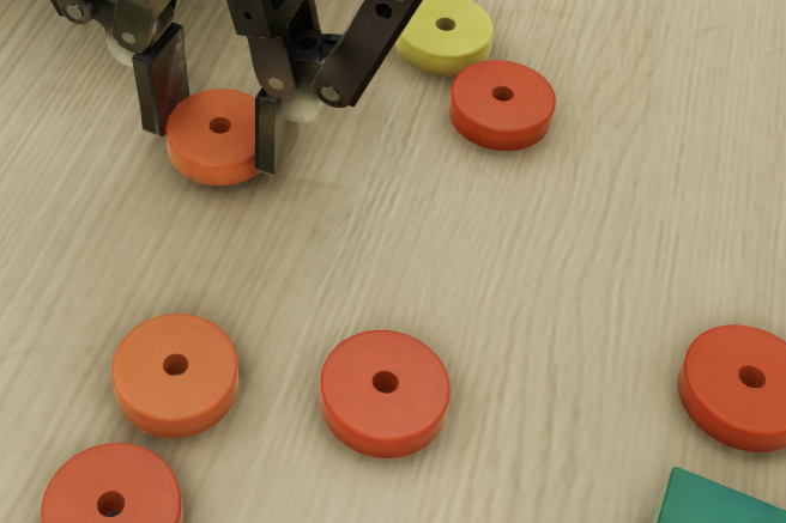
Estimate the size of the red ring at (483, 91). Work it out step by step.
Real size ~ 3.6 cm
Edge pixels: (450, 95), (553, 115)
Size in pixels = sqrt((553 - 450)**2 + (115 - 95)**2) = 105 px
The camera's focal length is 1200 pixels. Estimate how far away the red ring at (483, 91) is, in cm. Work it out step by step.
Depth = focal length * real size / size in pixels = 1200 * 3.6 / 105 = 41.1 cm
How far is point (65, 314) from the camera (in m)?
0.368
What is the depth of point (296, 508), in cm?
32.2
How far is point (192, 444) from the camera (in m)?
0.336
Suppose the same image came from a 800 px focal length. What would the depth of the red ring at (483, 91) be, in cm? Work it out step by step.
Depth = focal length * real size / size in pixels = 800 * 3.6 / 105 = 27.4 cm
